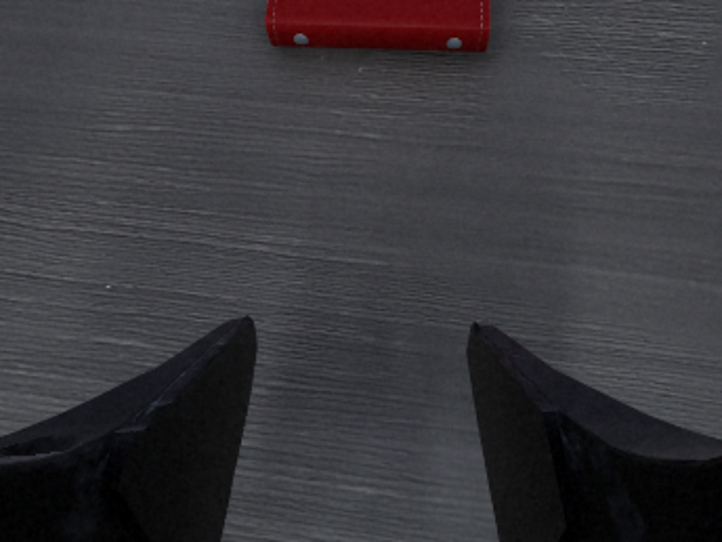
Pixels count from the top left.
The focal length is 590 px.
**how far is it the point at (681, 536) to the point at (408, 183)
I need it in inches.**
roughly 8.5 inches

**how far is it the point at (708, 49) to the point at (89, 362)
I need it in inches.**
roughly 12.5 inches

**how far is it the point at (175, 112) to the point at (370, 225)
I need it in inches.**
roughly 4.4 inches

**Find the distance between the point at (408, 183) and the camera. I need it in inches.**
roughly 10.4 inches

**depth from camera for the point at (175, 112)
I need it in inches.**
roughly 11.1 inches

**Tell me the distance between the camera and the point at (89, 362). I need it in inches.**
roughly 9.9 inches

